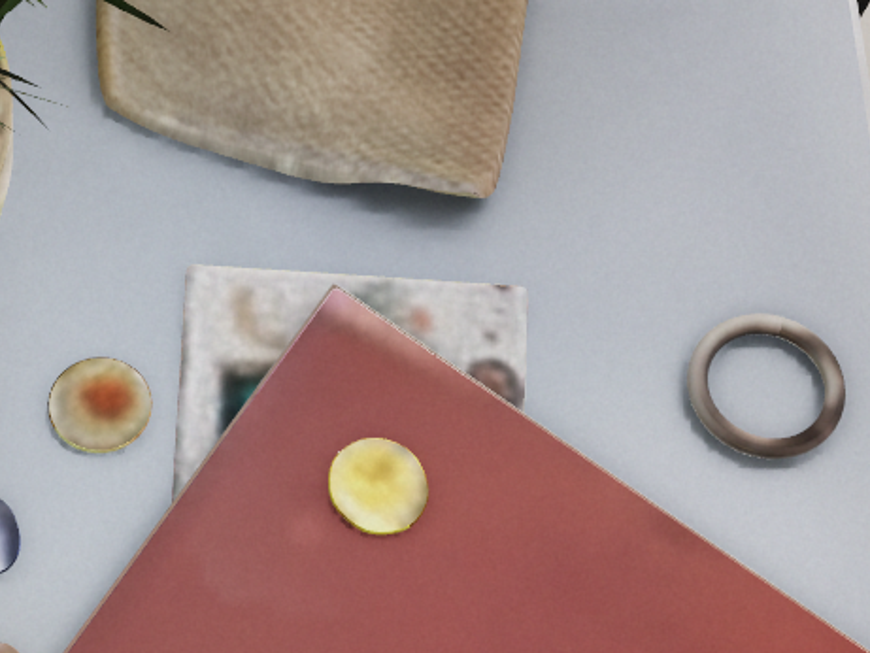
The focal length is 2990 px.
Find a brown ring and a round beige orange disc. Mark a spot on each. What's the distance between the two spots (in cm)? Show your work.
Brown ring: pixel (789, 331), depth ≈ 138.2 cm
Round beige orange disc: pixel (85, 401), depth ≈ 133.8 cm
Gap in the image plane ≈ 32.3 cm
Depth gap = 138.2 - 133.8 = 4.4 cm
Straight-line distance = sqrt(gap in the image plane^2 + depth gap^2) = sqrt(32.3^2 + 4.4^2) = 32.6 cm
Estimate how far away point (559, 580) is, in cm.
132.6
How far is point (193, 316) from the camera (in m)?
1.36
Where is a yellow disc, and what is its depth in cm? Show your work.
Pixel: (372, 497)
Edges: (328, 485), (427, 485)
Apparent span = 427 - 328 = 99 px
Physical span ≈ 4.4 cm
Depth = focal length * physical span / apparent span = 2990 * 4.4 / 99 = 132.9 cm
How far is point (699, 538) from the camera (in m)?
1.34
